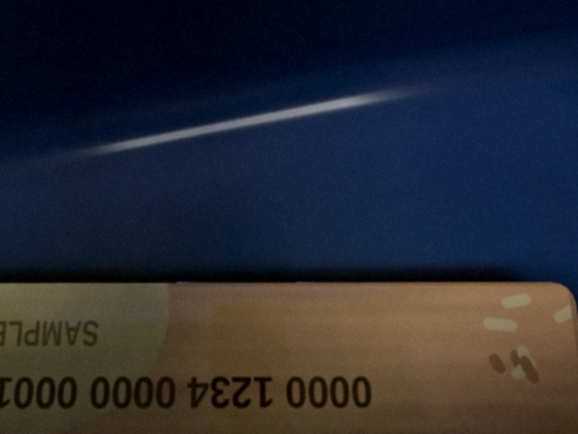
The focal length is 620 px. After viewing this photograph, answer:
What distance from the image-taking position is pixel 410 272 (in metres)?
0.103

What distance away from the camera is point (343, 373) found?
0.283ft

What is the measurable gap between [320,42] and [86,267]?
5.1 cm

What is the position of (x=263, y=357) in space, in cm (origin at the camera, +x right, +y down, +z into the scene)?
(-0.4, 1.9, 8.6)

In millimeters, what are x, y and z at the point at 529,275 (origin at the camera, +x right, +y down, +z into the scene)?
(39, 9, 105)

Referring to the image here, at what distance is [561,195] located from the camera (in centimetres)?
10.7

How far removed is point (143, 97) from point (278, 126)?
0.023 m

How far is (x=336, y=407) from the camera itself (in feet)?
0.279

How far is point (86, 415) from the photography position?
0.269 feet

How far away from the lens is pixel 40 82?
0.287 feet

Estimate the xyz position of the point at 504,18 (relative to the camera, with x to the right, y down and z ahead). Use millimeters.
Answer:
(34, -32, 101)

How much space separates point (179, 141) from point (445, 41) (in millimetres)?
46

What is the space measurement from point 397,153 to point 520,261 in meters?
0.026

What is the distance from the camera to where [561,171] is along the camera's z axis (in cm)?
10.8

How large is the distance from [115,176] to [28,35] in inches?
1.18

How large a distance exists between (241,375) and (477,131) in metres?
0.057

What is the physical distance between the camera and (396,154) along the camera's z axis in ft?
0.345

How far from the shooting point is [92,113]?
97mm
